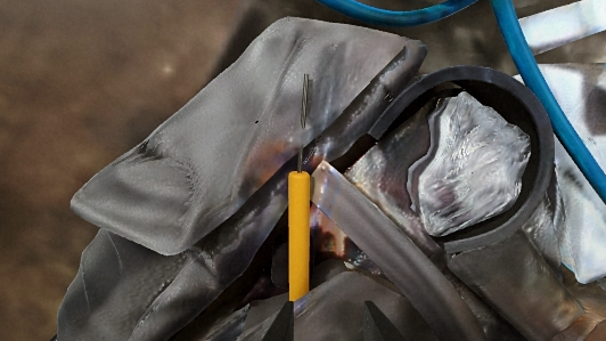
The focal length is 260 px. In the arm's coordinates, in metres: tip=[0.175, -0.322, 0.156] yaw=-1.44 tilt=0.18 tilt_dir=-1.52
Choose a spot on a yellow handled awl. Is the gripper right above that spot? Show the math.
Yellow handled awl: pixel (301, 258)
Going straight down, the gripper lands at: (302, 223)
Offset right in the picture ≈ -0.006 m
Offset up in the picture ≈ -0.002 m
Picture right, in the arm's axes = (cos(yaw), sin(yaw)) = (cos(-1.44), sin(-1.44)) = (0.130, -0.991)
Picture up, in the arm's axes = (-sin(yaw), cos(yaw)) = (0.991, 0.130)
Move = offset right · picture right + offset up · picture up = -0.006 · (0.130, -0.991) + (-0.002) · (0.991, 0.130) = (-0.003, 0.006) m
Goal = tip + move = (0.175, -0.322) + (-0.003, 0.006) = (0.172, -0.316) m
Length of the move = √((-0.003)² + 0.006²) = 0.007 m
Lined up (within 0.02 m)? 0.007 < 0.02, so yes
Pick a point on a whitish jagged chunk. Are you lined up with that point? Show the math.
Whitish jagged chunk: pixel (506, 156)
Going straight down, the gripper lands at: (302, 223)
Offset right in the picture ≈ 0.120 m
Offset up in the picture ≈ 0.049 m
Picture right, in the arm's axes = (cos(yaw), sin(yaw)) = (cos(-1.44), sin(-1.44)) = (0.130, -0.991)
Picture up, in the arm's axes = (-sin(yaw), cos(yaw)) = (0.991, 0.130)
Move = offset right · picture right + offset up · picture up = 0.120 · (0.130, -0.991) + 0.049 · (0.991, 0.130) = (0.064, -0.113) m
Goal = tip + move = (0.175, -0.322) + (0.064, -0.113) = (0.239, -0.435) m
Length of the move = √(0.064² + (-0.113)²) = 0.130 m
Lined up (within 0.02 m)? 0.130 ≥ 0.02, so no
